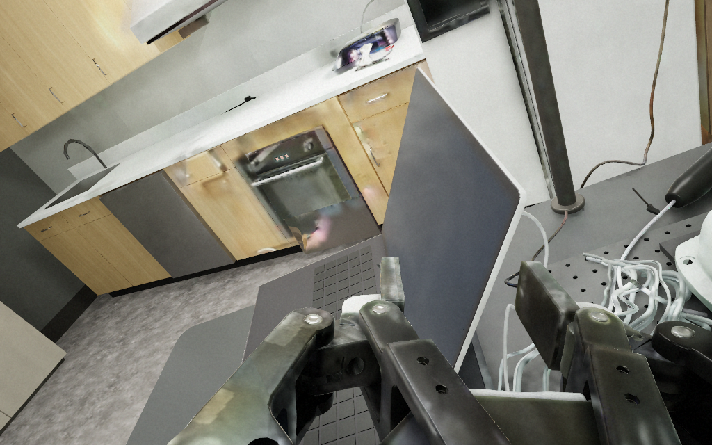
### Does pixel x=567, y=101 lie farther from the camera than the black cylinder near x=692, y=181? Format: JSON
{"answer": true}

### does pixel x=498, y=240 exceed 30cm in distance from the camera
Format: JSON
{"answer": false}

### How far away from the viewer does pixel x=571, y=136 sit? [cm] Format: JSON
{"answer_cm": 170.5}

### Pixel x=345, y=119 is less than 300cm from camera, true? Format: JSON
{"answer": true}

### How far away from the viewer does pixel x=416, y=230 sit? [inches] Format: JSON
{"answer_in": 17.3}

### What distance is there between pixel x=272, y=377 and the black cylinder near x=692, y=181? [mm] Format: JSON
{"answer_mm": 686}

